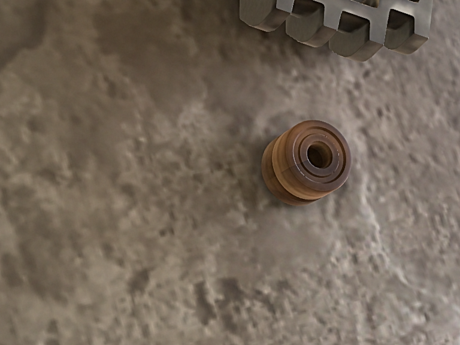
the brown round spacer grip opening: 1.6 in
the brown round spacer depth: 29.3 in
